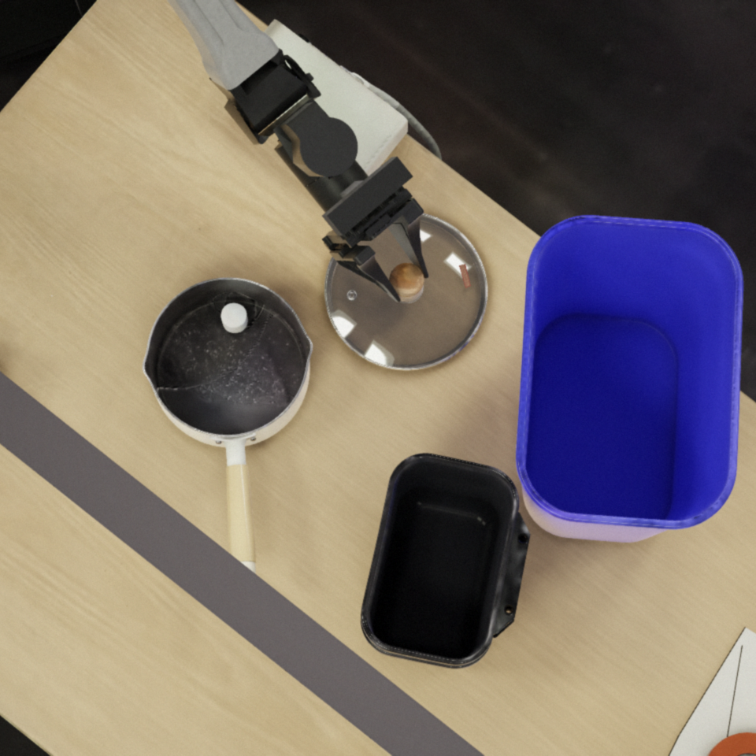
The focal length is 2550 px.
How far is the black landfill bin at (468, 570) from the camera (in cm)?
241.2
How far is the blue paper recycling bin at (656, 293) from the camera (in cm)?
257.4
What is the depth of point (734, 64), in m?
3.516
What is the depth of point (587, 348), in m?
2.665
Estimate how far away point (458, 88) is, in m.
3.491
